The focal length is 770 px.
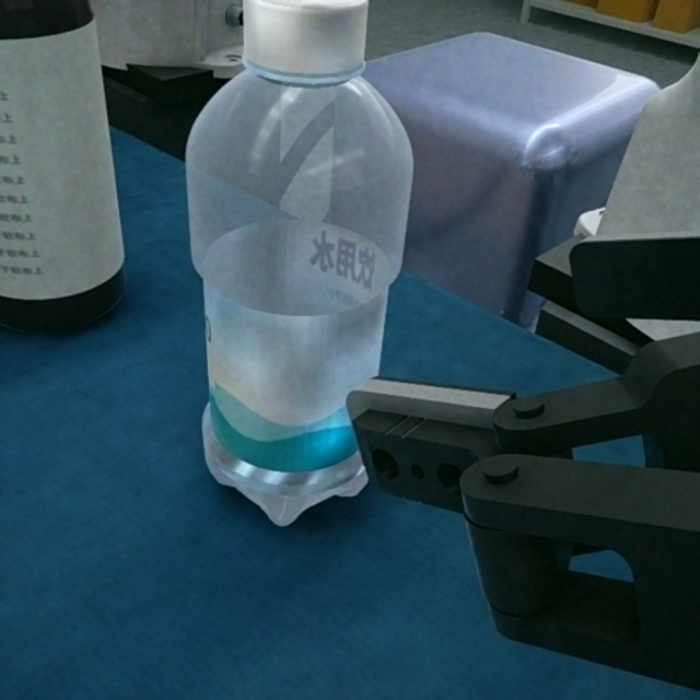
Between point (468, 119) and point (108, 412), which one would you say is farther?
point (468, 119)

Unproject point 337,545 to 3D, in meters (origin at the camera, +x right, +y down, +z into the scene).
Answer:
(-0.004, 0.066, 0.259)

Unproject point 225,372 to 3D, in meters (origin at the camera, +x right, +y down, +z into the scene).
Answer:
(-0.037, 0.007, 0.229)

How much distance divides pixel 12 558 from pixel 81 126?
162 mm

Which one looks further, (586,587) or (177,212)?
(177,212)

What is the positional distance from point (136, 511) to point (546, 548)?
18.9 cm

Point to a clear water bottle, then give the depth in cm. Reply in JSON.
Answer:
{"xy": [327, 173], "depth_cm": 18.3}

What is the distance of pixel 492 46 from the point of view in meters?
0.66

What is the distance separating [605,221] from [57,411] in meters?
0.28

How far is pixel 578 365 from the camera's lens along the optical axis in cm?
34.9

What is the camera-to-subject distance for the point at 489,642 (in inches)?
9.19

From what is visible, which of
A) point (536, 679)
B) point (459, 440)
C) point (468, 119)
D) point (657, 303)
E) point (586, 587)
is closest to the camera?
point (586, 587)

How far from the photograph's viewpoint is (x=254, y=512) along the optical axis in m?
0.27

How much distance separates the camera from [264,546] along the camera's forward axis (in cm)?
25.6

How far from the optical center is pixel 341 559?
0.25 m

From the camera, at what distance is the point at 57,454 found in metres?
0.28

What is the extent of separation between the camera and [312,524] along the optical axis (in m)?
0.27

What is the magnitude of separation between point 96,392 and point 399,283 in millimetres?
161
